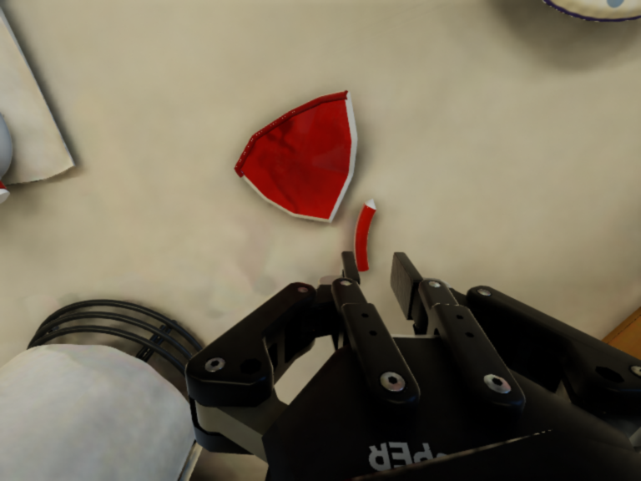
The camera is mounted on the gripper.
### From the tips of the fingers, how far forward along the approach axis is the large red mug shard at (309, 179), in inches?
2.0

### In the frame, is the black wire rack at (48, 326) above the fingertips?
No

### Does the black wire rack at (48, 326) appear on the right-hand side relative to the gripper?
No

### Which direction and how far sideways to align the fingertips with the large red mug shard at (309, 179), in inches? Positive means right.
-1.5

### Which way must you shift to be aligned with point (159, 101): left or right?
left

